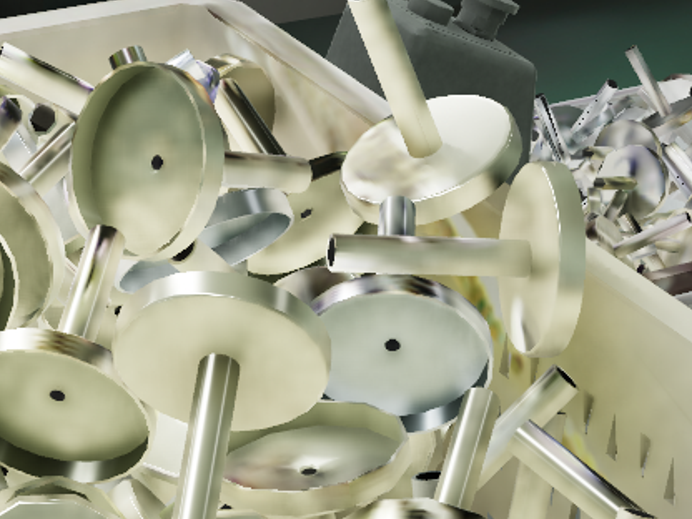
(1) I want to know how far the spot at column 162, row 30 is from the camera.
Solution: 50 in
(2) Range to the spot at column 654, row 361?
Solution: 41 in
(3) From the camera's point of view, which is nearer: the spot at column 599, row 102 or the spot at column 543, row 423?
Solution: the spot at column 543, row 423
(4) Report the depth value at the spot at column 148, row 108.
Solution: 40 in
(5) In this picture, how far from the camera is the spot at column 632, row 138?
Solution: 107 in
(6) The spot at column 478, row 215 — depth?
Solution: 44 in
